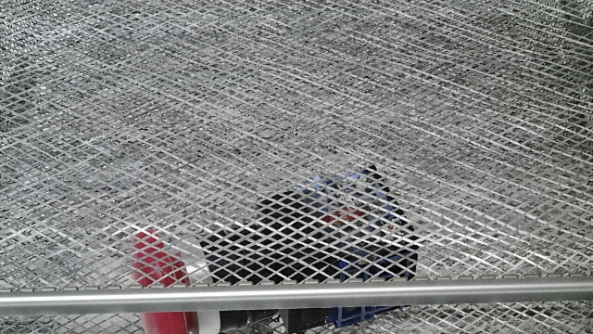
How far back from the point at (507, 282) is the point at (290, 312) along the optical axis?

Roughly 4.9 cm.

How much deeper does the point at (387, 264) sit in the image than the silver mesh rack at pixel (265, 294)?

My estimate is 4.9 cm.

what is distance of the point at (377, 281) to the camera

25.7 cm.

